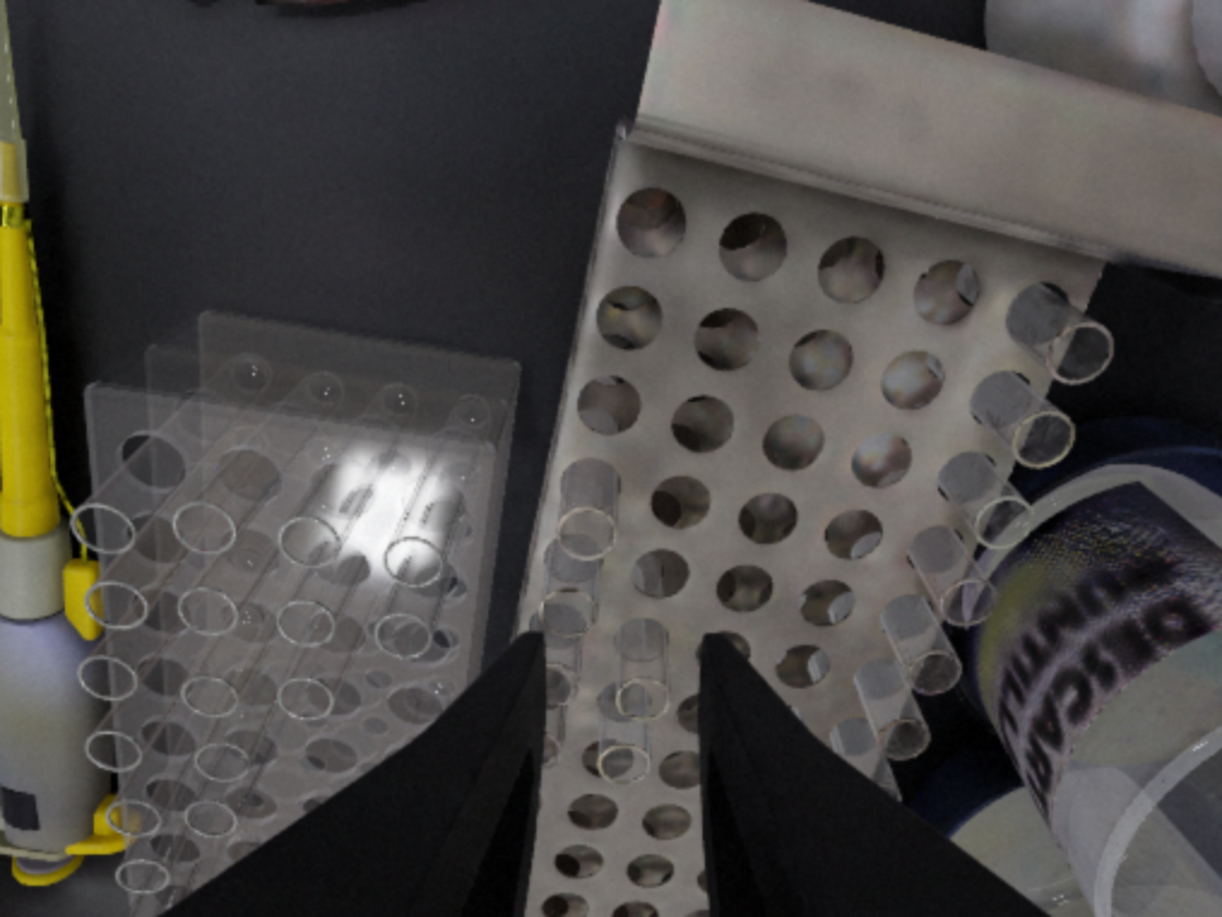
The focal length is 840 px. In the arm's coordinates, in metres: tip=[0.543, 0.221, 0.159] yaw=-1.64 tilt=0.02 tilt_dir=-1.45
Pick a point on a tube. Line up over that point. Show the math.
Tube: at (576, 535)
Going straight down, the gripper lands at: (622, 461)
Error right in the image ≈ -0.009 m
Error up in the image ≈ -0.011 m
Image right, in the arm's axes = (cos(yaw), sin(yaw)) = (cos(-1.64), sin(-1.64)) = (-0.069, -0.998)
Image up, in the arm's axes = (-sin(yaw), cos(yaw)) = (0.998, -0.069)
Move = error right × image right + error up × image up = -0.009 × (-0.069, -0.998) + (-0.011) × (0.998, -0.069) = (-0.010, 0.010) m
Target = tip + move = (0.543, 0.221) + (-0.010, 0.010) = (0.533, 0.231) m
Distance to move = √((-0.010)² + 0.010²) = 0.014 m
Lined up before moving (within 0.02 m)? 0.014 < 0.02, so yes
